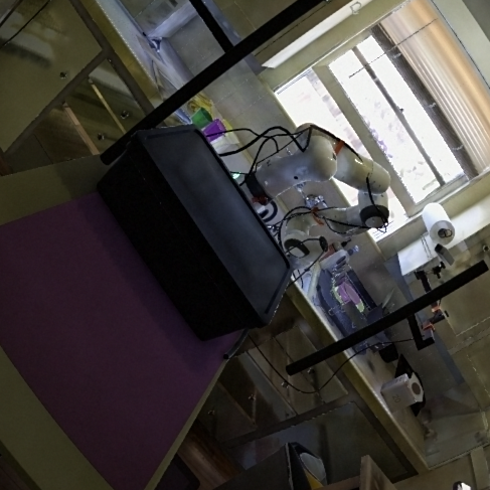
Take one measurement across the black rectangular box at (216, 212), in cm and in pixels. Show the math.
Actual size ~ 50.6 cm
Edges: (159, 127), (278, 303)
Apparent size = sqrt((278 - 159)**2 + (303 - 127)**2) = 212 px
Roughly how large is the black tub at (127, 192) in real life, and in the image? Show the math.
Actual size ~ 45.7 cm
Edges: (112, 165), (227, 333)
Apparent size = sqrt((227 - 112)**2 + (333 - 165)**2) = 204 px
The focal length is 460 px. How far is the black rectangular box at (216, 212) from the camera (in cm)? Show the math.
Distance from the camera = focal length * actual size / apparent size = 460 * 50.6 / 212 = 109.8 cm
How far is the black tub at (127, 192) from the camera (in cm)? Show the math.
Distance from the camera = focal length * actual size / apparent size = 460 * 45.7 / 204 = 103.0 cm
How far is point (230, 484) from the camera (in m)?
1.848
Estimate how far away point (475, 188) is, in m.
2.026
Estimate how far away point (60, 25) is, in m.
1.743
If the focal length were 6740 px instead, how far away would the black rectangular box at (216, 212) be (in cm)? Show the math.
Distance from the camera = focal length * actual size / apparent size = 6740 * 50.6 / 212 = 1608.7 cm
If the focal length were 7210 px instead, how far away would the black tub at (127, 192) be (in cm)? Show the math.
Distance from the camera = focal length * actual size / apparent size = 7210 * 45.7 / 204 = 1615.2 cm
